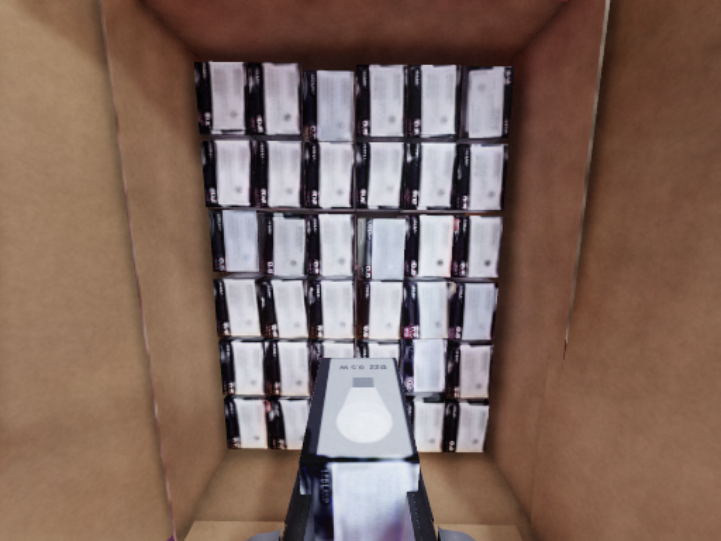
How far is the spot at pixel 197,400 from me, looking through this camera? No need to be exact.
roughly 23 cm
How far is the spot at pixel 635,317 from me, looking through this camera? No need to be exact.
roughly 14 cm
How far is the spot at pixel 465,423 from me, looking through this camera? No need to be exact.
roughly 26 cm
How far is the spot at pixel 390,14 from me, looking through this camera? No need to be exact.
roughly 18 cm
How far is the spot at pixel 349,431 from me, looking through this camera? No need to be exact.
roughly 10 cm
